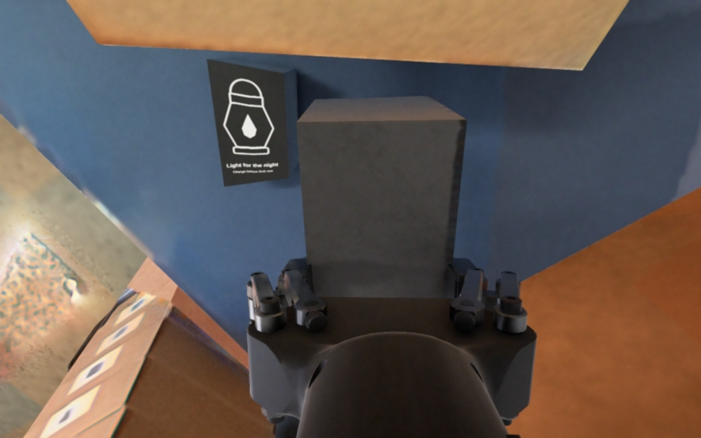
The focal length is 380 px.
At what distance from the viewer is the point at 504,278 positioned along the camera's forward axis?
14.7cm

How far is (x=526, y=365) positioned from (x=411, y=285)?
0.085 metres

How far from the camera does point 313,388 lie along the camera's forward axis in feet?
0.299

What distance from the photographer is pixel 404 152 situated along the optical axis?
165 mm

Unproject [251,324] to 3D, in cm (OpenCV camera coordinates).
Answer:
(-3.3, 3.5, 12.5)

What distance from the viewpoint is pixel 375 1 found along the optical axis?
18.8cm

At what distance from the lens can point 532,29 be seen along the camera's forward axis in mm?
200

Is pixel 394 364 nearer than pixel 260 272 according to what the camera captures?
Yes

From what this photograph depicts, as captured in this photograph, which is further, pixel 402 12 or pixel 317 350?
pixel 402 12

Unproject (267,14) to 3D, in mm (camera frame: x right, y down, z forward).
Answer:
(-42, -102, 190)

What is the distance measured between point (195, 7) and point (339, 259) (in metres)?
0.143

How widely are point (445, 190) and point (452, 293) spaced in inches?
1.93

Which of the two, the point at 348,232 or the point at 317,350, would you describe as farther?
the point at 348,232

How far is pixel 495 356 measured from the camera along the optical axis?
109 mm

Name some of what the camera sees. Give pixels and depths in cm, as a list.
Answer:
- black box (257, 133): 38.8 cm
- long dark grey box (381, 152): 16.5 cm

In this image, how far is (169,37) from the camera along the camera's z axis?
195mm

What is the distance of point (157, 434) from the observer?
531 mm

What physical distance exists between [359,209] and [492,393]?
9.6cm
